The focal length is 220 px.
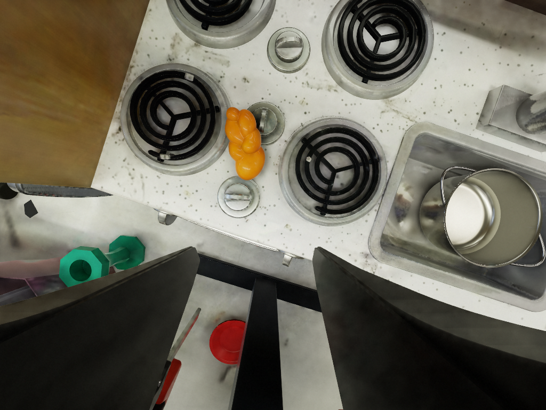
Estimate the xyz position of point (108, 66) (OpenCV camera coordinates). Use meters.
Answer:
(-0.183, -0.153, 0.242)

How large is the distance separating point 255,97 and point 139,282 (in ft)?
0.849

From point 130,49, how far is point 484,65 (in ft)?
1.430

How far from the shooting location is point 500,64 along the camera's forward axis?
271 mm

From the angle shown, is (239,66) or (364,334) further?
(239,66)

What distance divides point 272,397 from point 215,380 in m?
0.697

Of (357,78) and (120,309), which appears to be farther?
(357,78)

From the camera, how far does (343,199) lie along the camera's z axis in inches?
10.09

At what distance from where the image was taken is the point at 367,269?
27.9cm

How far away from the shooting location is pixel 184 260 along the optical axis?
0.093 m

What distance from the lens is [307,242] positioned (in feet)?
0.908

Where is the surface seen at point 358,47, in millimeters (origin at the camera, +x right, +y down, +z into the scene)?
(102, -190, 262)

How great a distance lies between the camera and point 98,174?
27.1 centimetres

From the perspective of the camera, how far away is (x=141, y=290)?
0.212 ft

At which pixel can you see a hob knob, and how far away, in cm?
[291, 49], 25.7 cm

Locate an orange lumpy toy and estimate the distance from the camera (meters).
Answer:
[246, 129], 0.239 meters

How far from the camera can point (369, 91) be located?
0.853 ft

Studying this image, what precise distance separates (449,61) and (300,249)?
0.298 metres

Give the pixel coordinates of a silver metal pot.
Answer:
(478, 223)

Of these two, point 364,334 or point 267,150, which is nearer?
point 364,334
